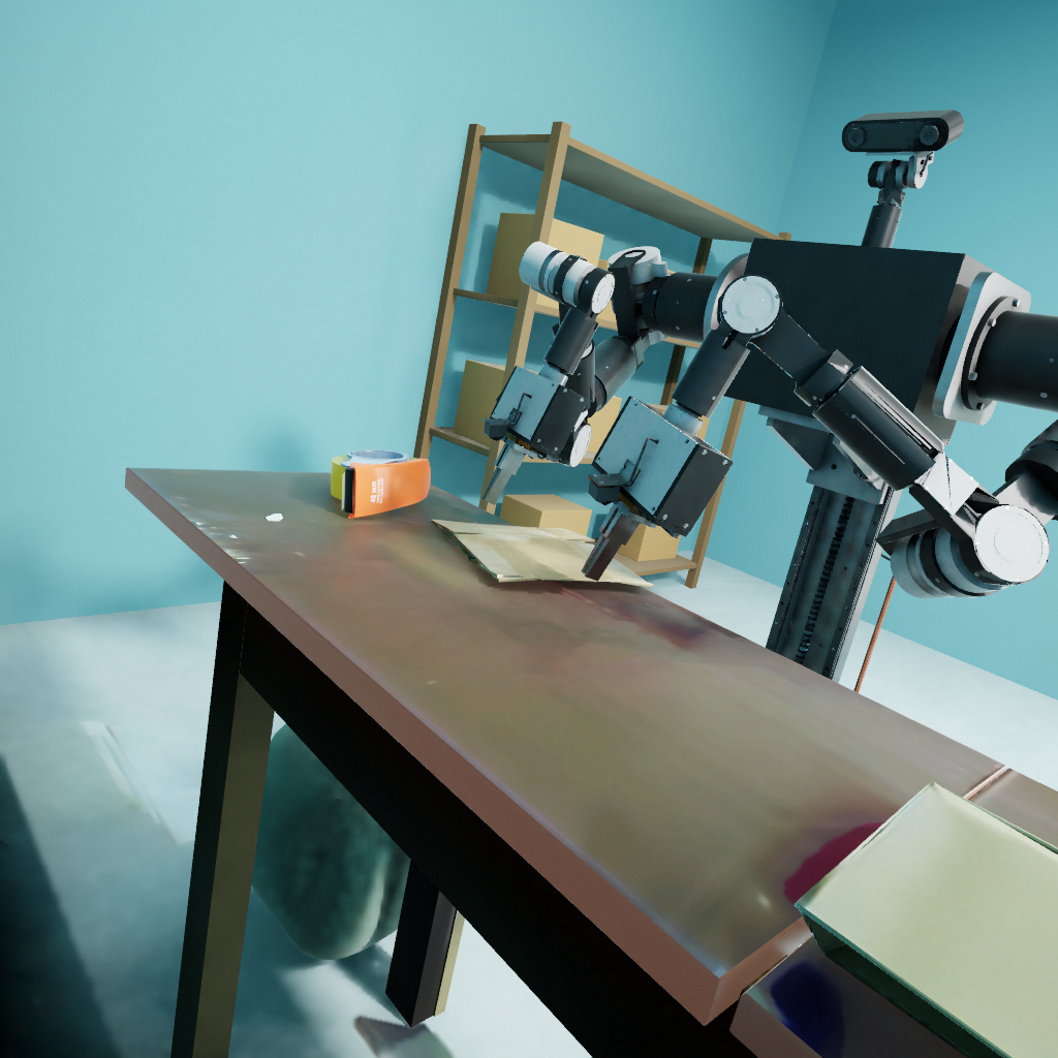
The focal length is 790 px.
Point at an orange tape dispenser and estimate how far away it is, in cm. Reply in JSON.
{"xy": [398, 487], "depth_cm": 97.7}
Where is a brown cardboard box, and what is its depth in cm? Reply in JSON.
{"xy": [512, 551], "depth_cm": 89.1}
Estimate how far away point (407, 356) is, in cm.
266.7
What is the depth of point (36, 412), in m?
1.955
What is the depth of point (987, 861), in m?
0.387
